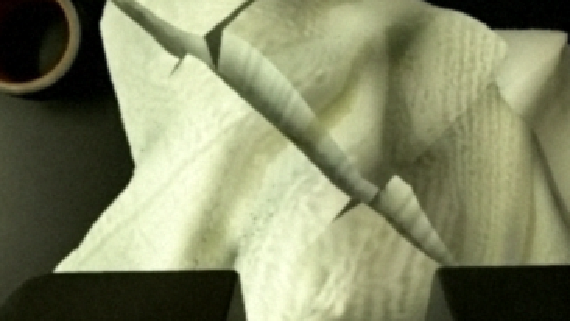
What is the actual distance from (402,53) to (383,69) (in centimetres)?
1.1

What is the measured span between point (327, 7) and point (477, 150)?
0.217 ft

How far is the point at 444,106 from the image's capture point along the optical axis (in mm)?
184

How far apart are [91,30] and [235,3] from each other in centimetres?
8.9

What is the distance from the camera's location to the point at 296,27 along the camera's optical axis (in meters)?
0.170

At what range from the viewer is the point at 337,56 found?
170 millimetres

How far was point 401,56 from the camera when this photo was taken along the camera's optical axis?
0.591ft

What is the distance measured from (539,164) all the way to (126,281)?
185 mm

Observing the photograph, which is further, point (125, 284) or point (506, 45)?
point (506, 45)

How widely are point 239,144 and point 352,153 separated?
0.032 meters

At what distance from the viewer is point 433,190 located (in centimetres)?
16.3

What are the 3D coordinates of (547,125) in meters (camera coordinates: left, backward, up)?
(-0.099, -0.213, 0.013)

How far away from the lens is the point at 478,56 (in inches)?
7.58

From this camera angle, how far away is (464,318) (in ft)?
0.155

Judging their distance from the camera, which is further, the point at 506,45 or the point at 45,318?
the point at 506,45

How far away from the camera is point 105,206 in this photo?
0.247 meters

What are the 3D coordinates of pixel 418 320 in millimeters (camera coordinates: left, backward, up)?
(-36, -160, -43)

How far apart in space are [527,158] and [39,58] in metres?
0.197

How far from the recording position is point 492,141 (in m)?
0.191

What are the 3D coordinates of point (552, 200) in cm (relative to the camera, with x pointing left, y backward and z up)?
(-9.6, -20.5, -1.4)

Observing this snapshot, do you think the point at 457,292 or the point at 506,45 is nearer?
the point at 457,292
